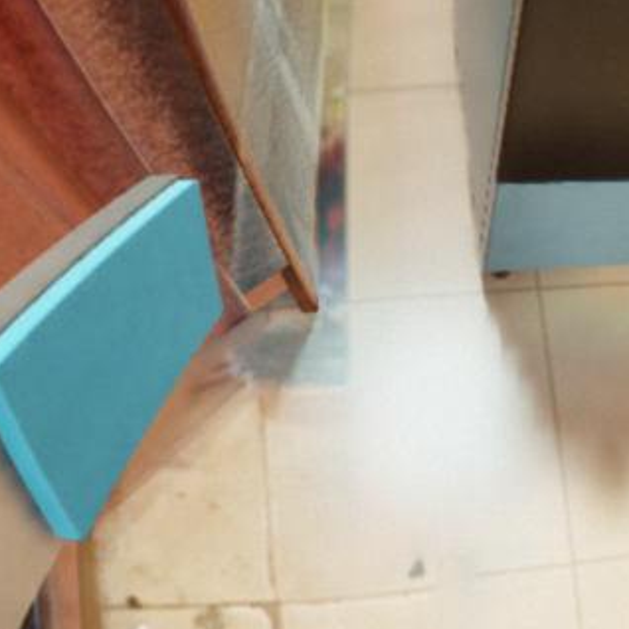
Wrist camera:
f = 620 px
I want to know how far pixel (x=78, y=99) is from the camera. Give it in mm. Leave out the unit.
314
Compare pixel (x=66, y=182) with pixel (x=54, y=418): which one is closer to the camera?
pixel (x=54, y=418)
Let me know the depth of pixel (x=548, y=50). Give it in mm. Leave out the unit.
375
